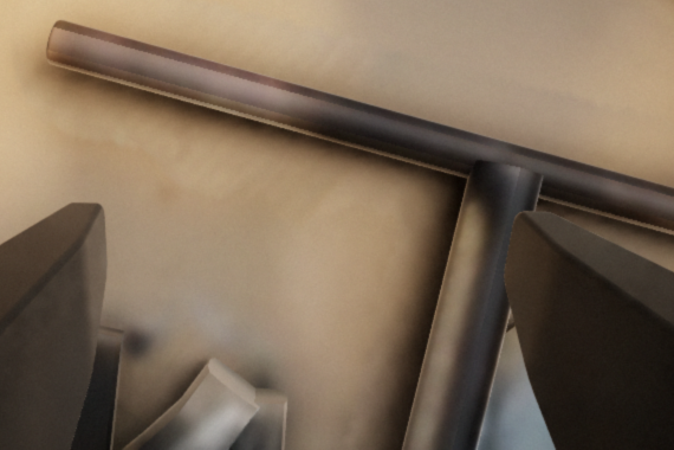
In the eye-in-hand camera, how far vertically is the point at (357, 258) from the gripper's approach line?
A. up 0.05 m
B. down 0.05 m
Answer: B.
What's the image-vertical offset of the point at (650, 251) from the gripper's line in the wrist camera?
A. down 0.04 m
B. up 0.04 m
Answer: A.
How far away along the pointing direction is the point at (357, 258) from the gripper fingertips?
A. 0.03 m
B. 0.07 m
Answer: B.
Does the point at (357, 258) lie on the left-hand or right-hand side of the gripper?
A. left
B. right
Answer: B.
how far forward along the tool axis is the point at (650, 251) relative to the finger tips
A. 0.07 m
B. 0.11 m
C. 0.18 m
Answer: A.
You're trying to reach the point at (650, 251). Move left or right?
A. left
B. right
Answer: B.
